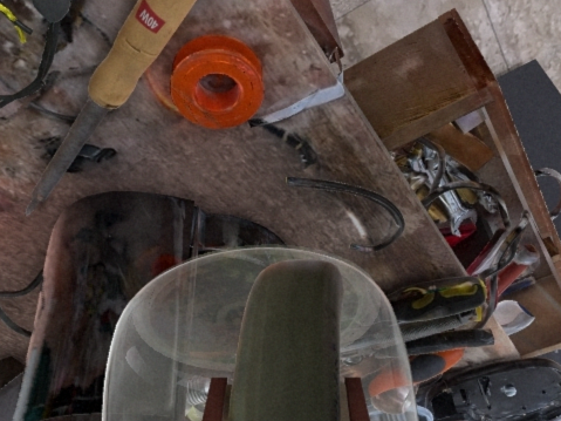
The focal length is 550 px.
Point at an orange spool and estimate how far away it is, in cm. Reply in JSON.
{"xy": [202, 53], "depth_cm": 28.7}
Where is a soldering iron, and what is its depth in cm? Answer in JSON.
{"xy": [143, 46], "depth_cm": 27.6}
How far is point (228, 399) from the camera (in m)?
0.119
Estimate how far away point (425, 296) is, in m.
0.467
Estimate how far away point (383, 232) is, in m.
0.435
